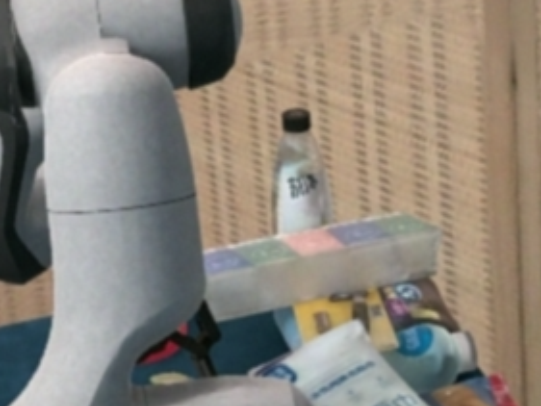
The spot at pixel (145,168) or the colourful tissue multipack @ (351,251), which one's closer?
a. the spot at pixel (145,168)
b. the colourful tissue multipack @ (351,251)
a

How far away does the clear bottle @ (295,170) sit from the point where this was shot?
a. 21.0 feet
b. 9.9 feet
b

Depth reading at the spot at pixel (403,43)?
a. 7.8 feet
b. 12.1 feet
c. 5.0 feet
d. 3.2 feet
b

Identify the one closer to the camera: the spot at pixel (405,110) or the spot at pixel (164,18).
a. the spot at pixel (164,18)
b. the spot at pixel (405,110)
a

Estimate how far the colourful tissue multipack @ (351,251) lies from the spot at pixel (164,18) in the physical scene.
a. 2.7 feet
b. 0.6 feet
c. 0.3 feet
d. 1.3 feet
a

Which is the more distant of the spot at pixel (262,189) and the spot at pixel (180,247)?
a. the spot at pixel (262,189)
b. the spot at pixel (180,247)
a

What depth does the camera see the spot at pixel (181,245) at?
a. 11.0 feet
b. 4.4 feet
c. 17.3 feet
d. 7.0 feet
d

